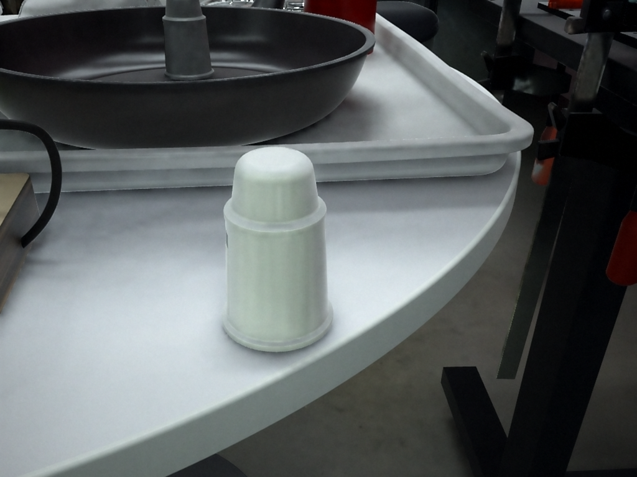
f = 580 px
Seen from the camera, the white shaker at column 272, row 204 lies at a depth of 0.202 m.
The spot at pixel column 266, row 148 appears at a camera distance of 0.216 m.
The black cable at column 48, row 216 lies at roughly 0.272 m from the camera.
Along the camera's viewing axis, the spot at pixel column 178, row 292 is 0.260 m out.
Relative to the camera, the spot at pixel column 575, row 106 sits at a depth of 0.468 m.
